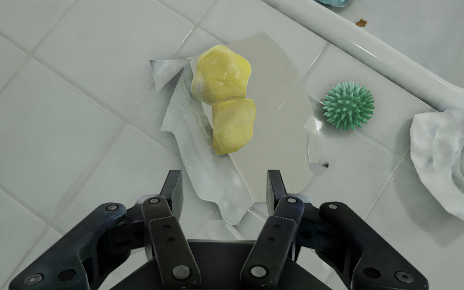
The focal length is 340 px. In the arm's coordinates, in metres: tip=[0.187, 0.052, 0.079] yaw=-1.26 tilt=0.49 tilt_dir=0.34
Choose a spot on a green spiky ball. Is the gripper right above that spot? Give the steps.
Green spiky ball: pixel (342, 104)
Going straight down, the gripper lands at: (228, 184)
Offset right in the picture ≈ 0.093 m
Offset up in the picture ≈ 0.065 m
Picture right, in the arm's axes = (cos(yaw), sin(yaw)) = (cos(-1.26), sin(-1.26)) = (0.306, -0.952)
Picture up, in the arm's axes = (-sin(yaw), cos(yaw)) = (0.952, 0.306)
Move = offset right × picture right + offset up × picture up = 0.093 × (0.306, -0.952) + 0.065 × (0.952, 0.306) = (0.090, -0.069) m
Goal = tip + move = (0.187, 0.052) + (0.090, -0.069) = (0.277, -0.017) m
Length of the move = √(0.090² + (-0.069)²) = 0.113 m
Lined up (within 0.02 m)? 0.113 ≥ 0.02, so no
